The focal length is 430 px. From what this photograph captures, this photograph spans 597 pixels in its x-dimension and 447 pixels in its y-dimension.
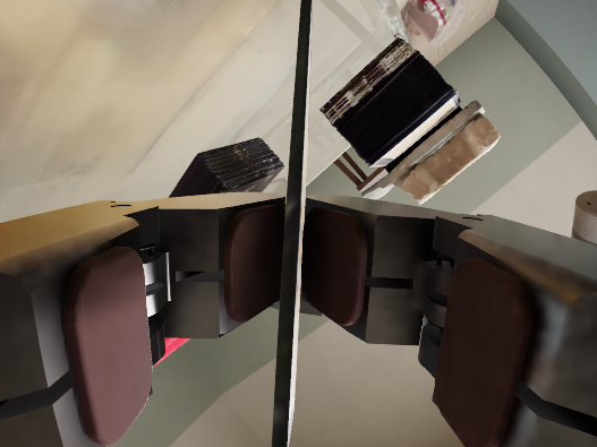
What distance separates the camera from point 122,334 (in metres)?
0.061

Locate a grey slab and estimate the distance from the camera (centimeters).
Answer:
(471,110), 64.6 centimeters

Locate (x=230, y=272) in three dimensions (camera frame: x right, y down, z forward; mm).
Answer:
(-16, 12, 103)

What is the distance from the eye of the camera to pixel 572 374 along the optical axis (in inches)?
1.71

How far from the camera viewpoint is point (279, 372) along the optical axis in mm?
95

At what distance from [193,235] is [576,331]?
8.1 centimetres

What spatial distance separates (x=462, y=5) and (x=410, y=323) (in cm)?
186.0

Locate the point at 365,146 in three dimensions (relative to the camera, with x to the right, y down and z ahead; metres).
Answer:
(0.099, -0.116, 0.630)

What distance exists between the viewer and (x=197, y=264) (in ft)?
0.329

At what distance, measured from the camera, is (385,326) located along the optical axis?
0.340ft

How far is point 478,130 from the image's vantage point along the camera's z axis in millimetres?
654

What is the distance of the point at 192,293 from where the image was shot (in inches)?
3.99

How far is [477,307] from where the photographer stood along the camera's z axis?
6.1 cm

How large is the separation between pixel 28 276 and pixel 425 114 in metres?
0.608

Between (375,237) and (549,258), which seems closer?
(549,258)

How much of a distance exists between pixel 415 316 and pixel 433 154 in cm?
66.1

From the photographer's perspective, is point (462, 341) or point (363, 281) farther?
point (363, 281)

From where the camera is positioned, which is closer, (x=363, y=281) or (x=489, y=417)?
(x=489, y=417)

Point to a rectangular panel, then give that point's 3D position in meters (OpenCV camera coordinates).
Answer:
(295, 185), at (-0.001, -0.010, 0.111)

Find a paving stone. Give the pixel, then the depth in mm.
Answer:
[436, 165], 714 mm
